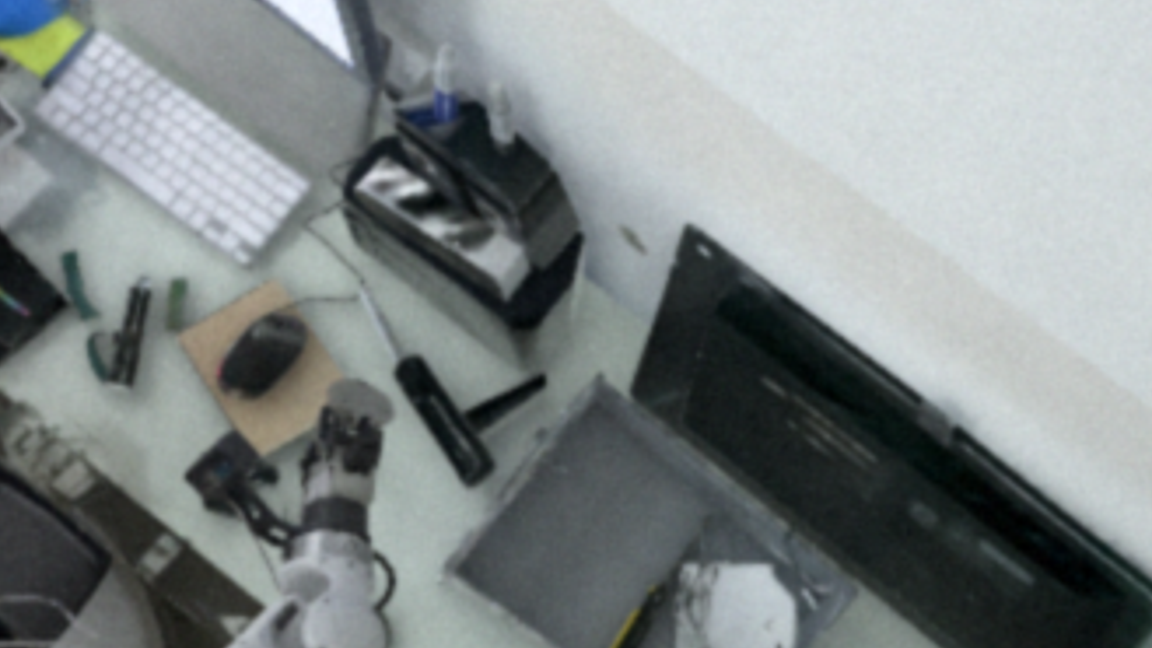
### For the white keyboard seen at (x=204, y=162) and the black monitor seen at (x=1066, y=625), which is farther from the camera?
the white keyboard

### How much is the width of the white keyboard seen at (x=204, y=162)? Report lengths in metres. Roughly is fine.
0.1 metres

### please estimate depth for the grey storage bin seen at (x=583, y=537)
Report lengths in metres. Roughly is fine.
1.8 metres

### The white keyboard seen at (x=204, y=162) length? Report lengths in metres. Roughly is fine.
0.3 metres

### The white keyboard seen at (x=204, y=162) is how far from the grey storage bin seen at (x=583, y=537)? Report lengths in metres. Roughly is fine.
0.6 metres

